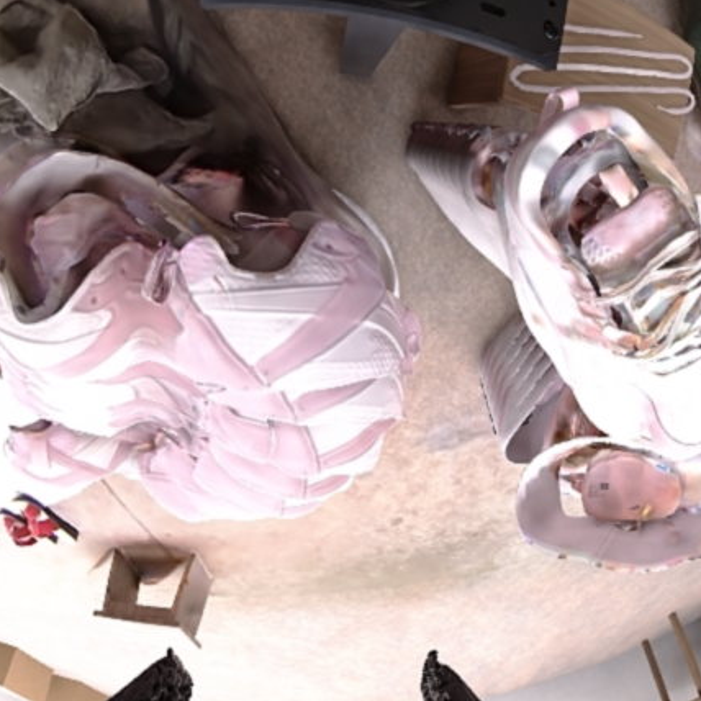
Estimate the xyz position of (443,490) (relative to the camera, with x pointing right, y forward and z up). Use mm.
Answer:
(216, 898, -320)

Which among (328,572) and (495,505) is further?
(328,572)

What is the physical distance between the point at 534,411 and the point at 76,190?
2.091 ft

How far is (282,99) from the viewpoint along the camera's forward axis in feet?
1.639

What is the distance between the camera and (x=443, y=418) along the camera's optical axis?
0.789 m

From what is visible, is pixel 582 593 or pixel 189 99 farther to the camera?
pixel 582 593

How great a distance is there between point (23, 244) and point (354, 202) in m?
0.475

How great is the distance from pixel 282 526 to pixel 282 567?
0.221 meters

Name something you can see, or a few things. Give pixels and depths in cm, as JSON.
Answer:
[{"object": "wooden stool", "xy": [179, 633], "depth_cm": 82.2}, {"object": "hollow oval shell", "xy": [696, 483], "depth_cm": 29.9}]

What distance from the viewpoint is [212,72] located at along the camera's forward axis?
336 millimetres

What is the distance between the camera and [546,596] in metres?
1.344

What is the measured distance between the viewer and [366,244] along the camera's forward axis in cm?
22.7

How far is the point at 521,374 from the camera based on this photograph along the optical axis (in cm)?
56.9

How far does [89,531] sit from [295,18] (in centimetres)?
131.6

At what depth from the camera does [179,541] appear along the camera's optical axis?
98.1 cm

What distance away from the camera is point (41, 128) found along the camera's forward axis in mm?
203

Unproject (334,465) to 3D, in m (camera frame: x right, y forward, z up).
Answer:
(-0.009, 0.241, -0.069)

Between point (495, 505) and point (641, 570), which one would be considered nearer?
point (641, 570)
